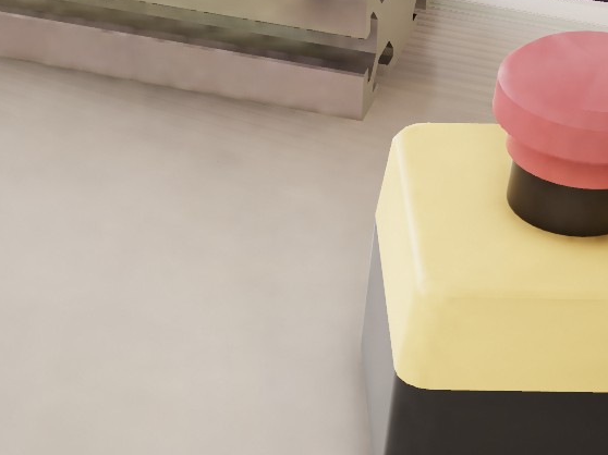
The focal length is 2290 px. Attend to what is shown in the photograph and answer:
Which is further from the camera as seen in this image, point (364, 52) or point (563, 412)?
point (364, 52)

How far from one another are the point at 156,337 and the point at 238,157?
8.0 cm

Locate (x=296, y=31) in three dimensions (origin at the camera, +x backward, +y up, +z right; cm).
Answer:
(-60.5, 5.2, -0.2)

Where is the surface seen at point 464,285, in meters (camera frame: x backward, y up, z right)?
(-0.437, -0.011, 0.031)

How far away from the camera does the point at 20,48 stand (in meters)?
0.620

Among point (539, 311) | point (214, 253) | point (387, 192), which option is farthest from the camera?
point (214, 253)

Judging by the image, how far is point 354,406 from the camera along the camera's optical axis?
500 mm

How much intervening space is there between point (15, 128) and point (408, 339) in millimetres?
184

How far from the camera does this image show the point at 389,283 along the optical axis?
468 millimetres

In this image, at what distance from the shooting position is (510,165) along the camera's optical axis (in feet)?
1.556

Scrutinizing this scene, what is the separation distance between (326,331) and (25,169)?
0.101m

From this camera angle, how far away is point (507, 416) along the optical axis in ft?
1.472

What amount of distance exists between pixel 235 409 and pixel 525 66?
0.344 ft

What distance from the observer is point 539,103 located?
1.435 ft

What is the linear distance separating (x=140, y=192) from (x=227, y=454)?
0.343 ft

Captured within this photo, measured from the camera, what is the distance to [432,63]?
24.66 inches

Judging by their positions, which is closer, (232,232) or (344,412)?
(344,412)

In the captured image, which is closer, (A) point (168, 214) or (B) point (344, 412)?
(B) point (344, 412)

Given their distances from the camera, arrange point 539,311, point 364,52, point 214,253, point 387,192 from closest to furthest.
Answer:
point 539,311, point 387,192, point 214,253, point 364,52

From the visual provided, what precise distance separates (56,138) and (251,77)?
0.177 ft

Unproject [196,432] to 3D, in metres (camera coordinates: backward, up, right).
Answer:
(-0.491, -0.044, -0.023)

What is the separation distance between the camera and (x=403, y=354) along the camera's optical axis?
0.446 m

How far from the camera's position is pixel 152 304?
530mm
